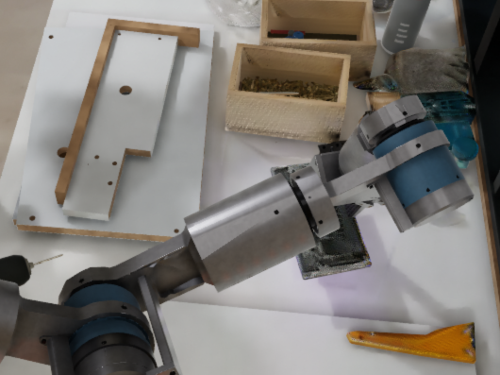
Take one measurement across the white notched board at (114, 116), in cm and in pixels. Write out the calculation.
Real span ≈ 11.3 cm
Edge pixels: (81, 106), (157, 129)
Span in pixels = √((157 - 81)² + (129 - 106)²) = 79 px
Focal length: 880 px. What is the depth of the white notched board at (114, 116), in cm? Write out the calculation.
Distance = focal length · real span / span in pixels = 880 · 11.3 / 79 = 125.9 cm
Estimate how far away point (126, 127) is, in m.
1.231
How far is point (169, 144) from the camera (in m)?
1.239
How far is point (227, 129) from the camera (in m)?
1.291
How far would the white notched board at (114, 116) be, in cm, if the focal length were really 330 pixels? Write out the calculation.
Distance = focal length · real span / span in pixels = 330 · 11.3 / 79 = 47.2 cm
